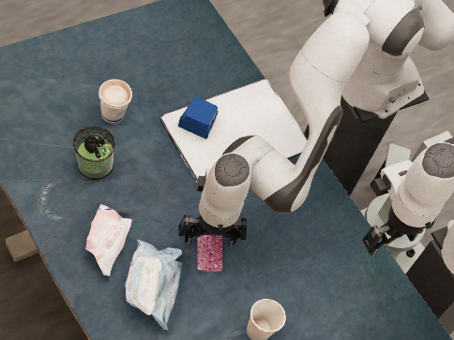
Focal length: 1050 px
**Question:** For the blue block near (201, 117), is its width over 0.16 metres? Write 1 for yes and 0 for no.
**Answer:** 0

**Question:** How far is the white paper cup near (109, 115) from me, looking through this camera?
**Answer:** 2.44 metres.

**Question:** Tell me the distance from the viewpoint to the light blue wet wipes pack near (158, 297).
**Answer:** Looks like 2.20 metres.

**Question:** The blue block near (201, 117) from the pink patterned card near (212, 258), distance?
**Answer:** Just about 0.34 metres.

